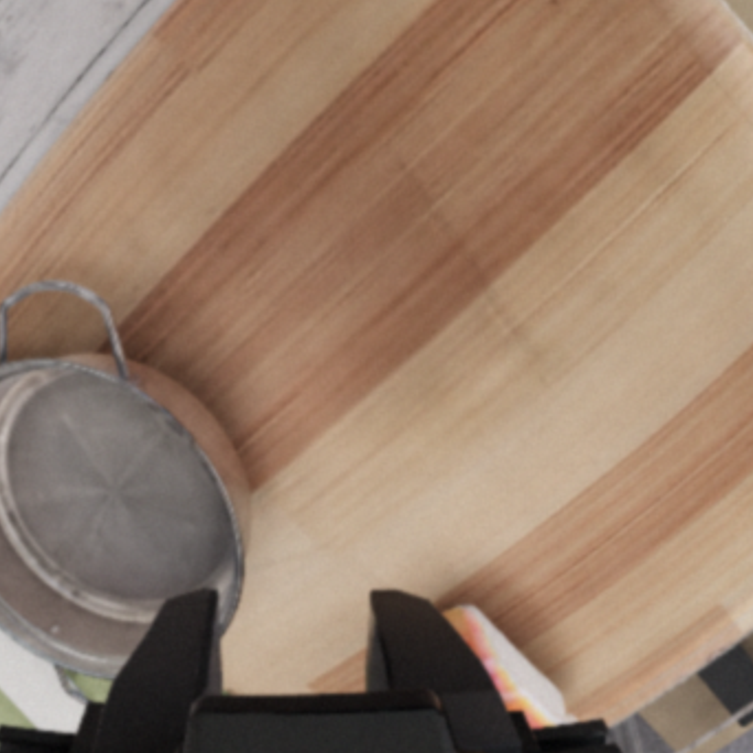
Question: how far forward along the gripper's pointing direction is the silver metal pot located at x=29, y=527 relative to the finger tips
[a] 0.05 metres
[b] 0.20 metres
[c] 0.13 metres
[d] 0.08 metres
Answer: [d]

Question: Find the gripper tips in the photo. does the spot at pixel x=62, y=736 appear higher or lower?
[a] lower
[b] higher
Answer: [a]

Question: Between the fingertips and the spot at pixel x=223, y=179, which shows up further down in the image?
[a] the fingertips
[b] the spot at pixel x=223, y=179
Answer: [a]

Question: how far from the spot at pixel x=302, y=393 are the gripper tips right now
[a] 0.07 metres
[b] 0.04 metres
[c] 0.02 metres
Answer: [a]

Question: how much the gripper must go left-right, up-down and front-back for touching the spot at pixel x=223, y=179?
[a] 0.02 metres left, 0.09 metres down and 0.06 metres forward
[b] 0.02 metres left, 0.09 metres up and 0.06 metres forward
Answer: [b]

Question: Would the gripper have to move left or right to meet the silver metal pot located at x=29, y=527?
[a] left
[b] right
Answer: [a]

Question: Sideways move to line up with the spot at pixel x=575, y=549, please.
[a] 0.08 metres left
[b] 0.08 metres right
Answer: [b]

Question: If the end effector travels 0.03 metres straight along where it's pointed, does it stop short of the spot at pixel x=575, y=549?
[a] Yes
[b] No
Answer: [a]

